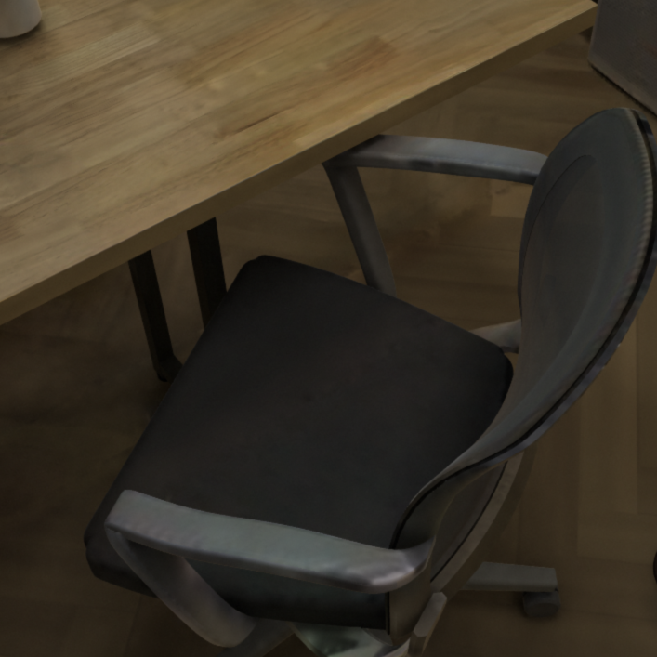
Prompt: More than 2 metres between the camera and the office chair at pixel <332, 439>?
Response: no

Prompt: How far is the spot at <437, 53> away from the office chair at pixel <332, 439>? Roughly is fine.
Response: 0.5 metres or so.

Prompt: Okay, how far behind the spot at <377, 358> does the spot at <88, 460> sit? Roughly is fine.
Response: by 0.5 metres

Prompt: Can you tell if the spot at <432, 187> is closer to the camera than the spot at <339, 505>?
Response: no

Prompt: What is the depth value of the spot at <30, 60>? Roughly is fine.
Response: About 1.4 metres.

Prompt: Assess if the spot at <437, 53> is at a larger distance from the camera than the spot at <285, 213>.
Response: no

